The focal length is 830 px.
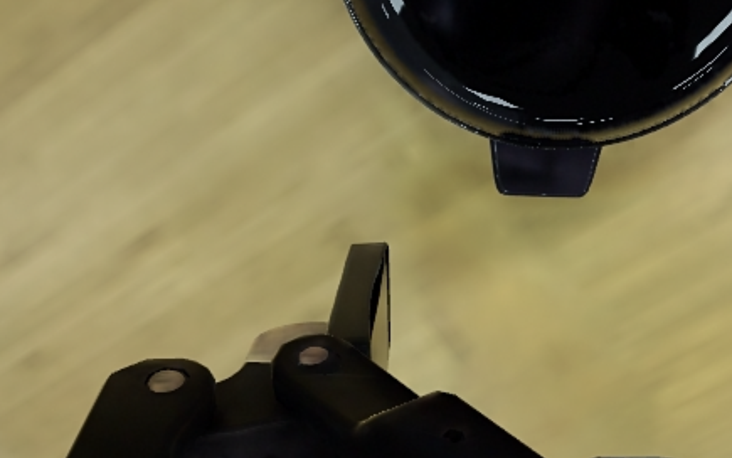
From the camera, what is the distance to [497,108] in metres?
0.22

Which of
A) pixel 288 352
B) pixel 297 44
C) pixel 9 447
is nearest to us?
pixel 288 352

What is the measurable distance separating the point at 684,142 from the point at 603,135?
0.267 feet

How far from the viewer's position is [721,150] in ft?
0.94

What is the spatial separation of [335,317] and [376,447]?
0.124ft

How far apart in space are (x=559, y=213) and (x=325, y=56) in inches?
4.04

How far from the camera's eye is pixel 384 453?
0.297 ft

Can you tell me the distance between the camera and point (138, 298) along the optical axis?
33.8cm

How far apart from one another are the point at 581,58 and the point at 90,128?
0.18m

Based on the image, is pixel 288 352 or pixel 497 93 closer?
pixel 288 352

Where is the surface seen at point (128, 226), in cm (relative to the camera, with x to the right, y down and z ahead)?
(-9.0, -0.1, 32.4)

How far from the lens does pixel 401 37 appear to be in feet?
0.70

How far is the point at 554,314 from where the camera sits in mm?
322

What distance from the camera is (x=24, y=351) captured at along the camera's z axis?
353mm

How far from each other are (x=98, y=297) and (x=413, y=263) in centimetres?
12.6

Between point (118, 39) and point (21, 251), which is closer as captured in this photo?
point (118, 39)

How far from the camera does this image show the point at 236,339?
34.1 cm

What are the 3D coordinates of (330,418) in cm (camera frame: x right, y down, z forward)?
(-0.4, 2.3, 10.1)

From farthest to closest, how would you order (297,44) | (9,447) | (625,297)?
(9,447), (625,297), (297,44)

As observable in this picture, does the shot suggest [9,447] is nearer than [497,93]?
No

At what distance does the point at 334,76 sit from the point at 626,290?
0.14 metres

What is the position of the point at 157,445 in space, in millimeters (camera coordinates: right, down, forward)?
(-23, 24, 96)

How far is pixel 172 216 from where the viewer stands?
1.052ft
